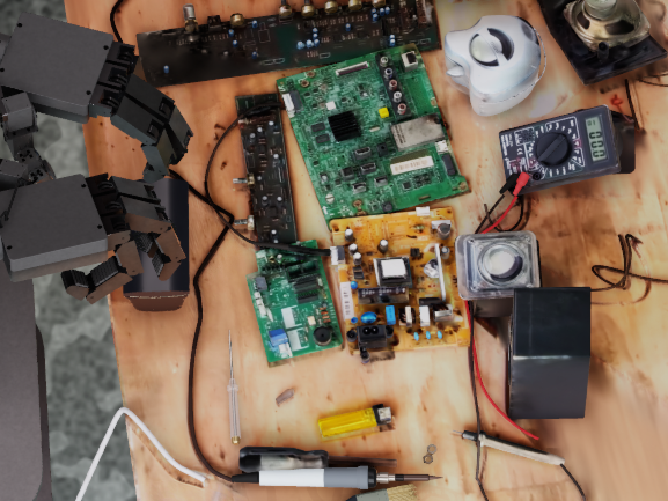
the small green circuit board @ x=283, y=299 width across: 0.08 m
